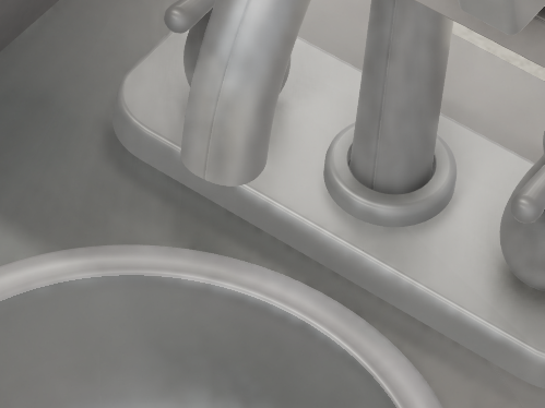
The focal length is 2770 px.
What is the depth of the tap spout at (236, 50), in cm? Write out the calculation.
Real size ≈ 1.9 cm
Edges: (202, 40), (287, 66)
Apparent size = √((287 − 202)² + (66 − 40)²) = 89 px
Depth = focal length × real size / apparent size = 2770 × 1.9 / 89 = 59.1 cm
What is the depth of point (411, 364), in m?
0.709
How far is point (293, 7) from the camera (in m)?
0.578
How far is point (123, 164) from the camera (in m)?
0.755
